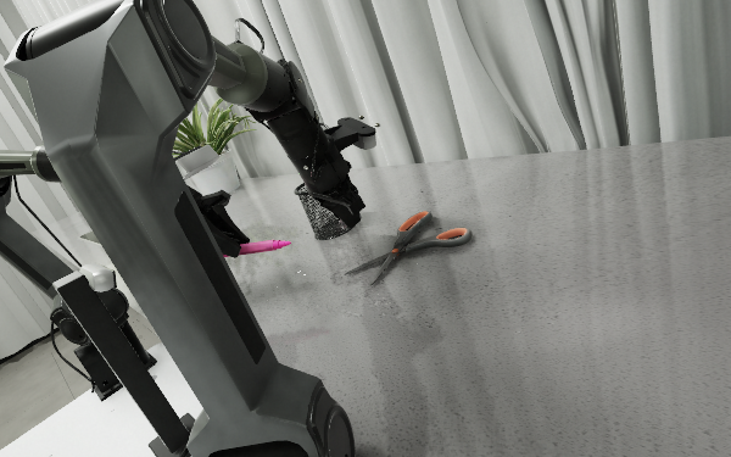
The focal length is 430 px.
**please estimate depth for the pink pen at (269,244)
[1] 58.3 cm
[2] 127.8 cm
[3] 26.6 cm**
[1] 58.3 cm

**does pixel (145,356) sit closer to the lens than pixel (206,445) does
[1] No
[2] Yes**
[1] No

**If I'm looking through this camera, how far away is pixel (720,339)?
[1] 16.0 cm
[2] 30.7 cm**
[2] 30.7 cm

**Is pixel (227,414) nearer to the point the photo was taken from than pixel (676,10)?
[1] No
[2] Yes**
[2] Yes

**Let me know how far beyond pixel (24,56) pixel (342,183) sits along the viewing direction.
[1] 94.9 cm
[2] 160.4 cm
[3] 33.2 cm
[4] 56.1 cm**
[3] 33.2 cm

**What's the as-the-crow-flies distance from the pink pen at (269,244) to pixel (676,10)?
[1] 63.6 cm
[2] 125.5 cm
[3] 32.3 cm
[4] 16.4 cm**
[1] 63.6 cm

